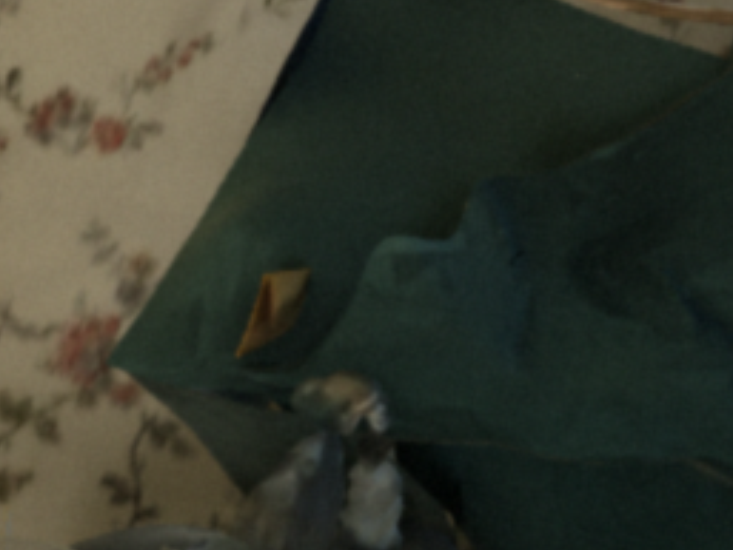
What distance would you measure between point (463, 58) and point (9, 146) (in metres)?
0.259

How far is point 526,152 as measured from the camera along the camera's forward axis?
149.8 centimetres

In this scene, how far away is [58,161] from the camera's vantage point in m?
1.730

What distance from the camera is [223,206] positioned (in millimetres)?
1501

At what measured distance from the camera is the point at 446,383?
4.670ft

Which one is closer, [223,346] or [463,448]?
[223,346]

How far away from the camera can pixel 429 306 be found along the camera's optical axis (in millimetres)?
1410

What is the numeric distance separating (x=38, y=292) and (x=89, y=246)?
0.028 metres

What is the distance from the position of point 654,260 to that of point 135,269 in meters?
0.350

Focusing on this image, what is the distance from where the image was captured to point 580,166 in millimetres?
1422

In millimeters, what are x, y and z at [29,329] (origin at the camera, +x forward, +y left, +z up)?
(1713, 138, -22)

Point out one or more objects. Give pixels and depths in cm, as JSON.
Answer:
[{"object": "teal bag", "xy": [694, 260], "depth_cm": 142.4}]

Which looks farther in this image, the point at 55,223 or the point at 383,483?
the point at 55,223

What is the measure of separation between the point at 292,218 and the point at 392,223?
35 millimetres

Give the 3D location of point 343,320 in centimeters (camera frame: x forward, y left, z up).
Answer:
(141.9, 0.8, -1.5)

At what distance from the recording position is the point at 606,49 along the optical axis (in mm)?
1512

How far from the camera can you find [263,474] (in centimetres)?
155.9

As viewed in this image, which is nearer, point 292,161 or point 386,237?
point 386,237
